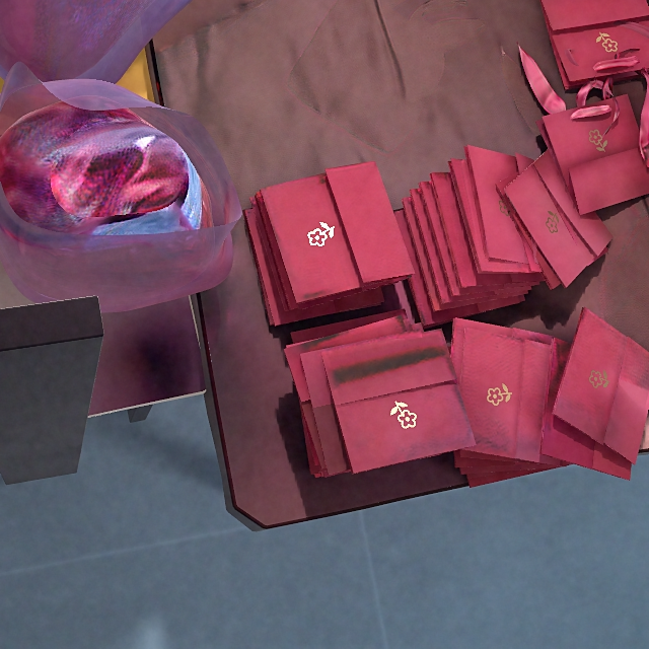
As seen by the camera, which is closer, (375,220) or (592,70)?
(375,220)

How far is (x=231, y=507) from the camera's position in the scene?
1424 mm

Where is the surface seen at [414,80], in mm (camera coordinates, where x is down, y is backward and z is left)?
(-298, -1546, -110)

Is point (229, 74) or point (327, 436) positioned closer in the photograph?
point (327, 436)

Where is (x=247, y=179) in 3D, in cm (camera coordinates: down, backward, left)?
(-16.9, -147.9, 8.9)

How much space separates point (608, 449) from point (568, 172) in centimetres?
33.5

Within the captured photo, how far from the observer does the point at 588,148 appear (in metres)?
1.547

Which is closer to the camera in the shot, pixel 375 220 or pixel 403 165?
pixel 375 220

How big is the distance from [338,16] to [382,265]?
0.352m

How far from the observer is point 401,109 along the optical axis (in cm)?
153.5

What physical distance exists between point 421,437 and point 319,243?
239mm

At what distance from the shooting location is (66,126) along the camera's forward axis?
122.3 cm

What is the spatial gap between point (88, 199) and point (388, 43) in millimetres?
515

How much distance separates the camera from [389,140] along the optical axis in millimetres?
1524

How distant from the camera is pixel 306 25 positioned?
1532 mm

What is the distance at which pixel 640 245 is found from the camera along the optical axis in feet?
5.129

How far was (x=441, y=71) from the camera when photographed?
5.105 feet
